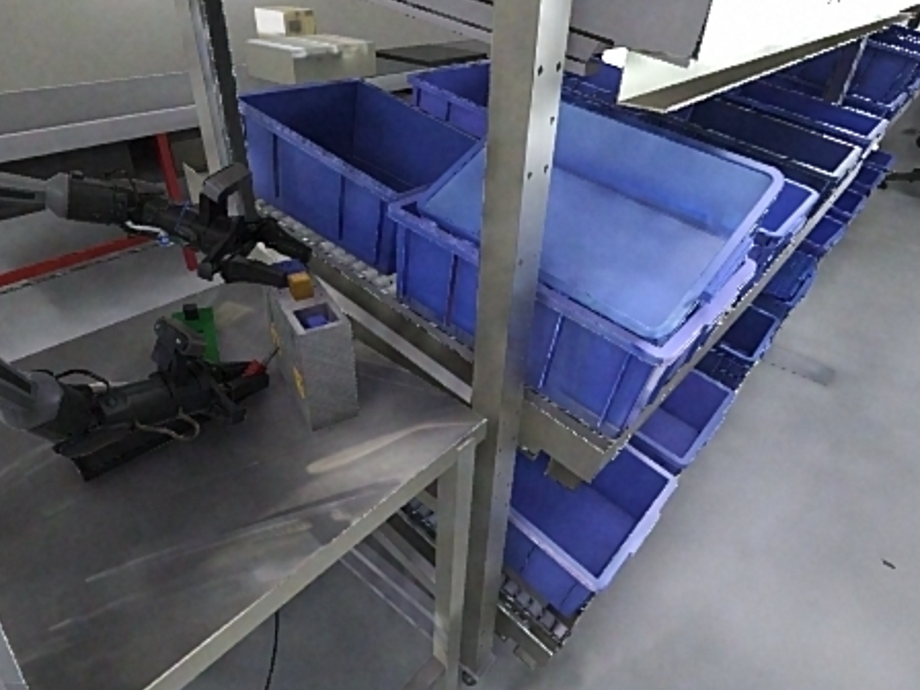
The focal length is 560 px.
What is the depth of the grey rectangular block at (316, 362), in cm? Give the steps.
Actual size ~ 20.3 cm
Edges: (300, 273), (328, 425)
Apparent size = sqrt((328 - 300)**2 + (425 - 273)**2) = 155 px
Depth = focal length * actual size / apparent size = 560 * 20.3 / 155 = 73.3 cm
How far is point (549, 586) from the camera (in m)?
1.13
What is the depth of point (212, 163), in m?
1.00
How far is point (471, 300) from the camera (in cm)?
85.2
